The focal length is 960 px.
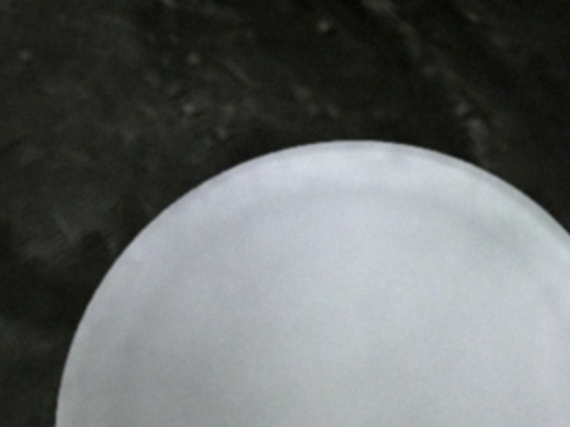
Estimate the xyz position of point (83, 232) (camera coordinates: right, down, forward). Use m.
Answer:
(-0.045, 0.004, 0.225)

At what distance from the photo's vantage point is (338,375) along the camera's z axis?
0.106 metres

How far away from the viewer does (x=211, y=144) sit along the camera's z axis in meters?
0.229

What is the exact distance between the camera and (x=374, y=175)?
0.115 meters

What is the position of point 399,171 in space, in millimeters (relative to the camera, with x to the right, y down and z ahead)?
(14, -5, 115)

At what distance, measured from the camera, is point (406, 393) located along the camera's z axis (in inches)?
4.10

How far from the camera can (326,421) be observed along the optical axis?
10.4 centimetres

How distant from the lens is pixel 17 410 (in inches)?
8.38

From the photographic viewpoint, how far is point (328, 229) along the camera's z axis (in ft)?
0.374

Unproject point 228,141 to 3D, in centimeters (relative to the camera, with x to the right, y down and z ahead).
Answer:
(-1.3, -1.7, 22.9)

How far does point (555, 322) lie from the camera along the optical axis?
0.345ft

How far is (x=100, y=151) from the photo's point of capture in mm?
231
